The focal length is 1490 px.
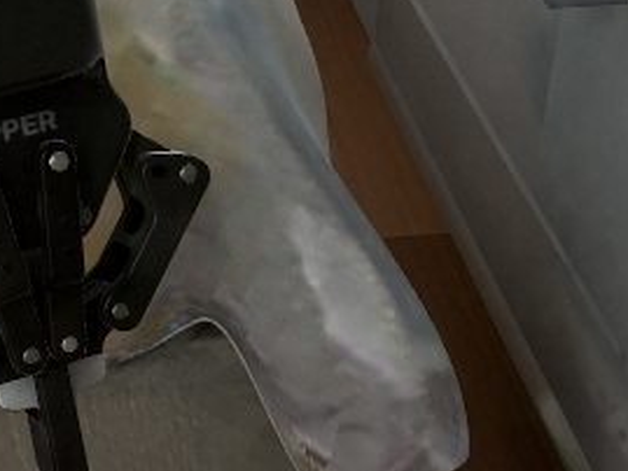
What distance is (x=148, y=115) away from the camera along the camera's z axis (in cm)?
90.6

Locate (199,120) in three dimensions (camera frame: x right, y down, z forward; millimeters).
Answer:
(-71, -72, 930)

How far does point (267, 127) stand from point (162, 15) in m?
0.10

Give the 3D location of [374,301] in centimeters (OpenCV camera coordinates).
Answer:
(4.0, 4.4, 100.2)

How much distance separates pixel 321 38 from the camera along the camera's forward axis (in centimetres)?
226.7

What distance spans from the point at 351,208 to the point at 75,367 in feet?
1.77

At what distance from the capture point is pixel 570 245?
156.1cm

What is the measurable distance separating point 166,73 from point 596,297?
728mm

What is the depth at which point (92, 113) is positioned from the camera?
1.459 ft

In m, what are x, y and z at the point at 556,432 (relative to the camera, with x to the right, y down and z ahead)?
(0.254, 0.208, 1.609)

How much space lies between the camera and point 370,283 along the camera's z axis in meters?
1.00

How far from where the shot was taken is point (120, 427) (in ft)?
3.29

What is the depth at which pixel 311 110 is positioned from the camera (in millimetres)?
1063

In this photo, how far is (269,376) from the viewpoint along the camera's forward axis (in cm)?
99.2

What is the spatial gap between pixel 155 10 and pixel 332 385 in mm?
277

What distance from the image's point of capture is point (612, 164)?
4.713 ft
